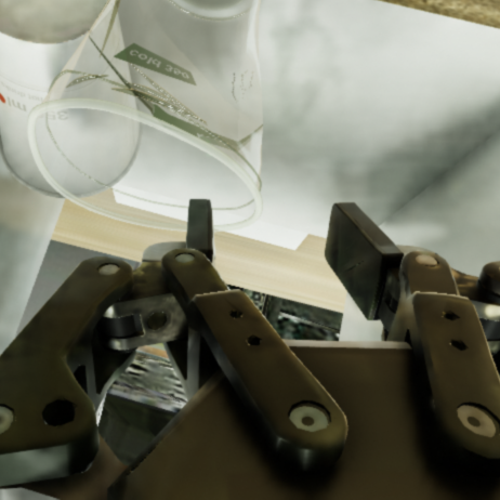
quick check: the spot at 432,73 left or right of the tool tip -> right
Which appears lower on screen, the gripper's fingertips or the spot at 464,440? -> the spot at 464,440
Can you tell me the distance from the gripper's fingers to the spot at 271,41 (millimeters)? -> 134 mm
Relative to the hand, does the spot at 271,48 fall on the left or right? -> right
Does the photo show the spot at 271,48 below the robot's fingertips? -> no
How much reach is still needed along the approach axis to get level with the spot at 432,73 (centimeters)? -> 11 cm
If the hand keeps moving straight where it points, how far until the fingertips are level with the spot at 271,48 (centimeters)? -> 13 cm
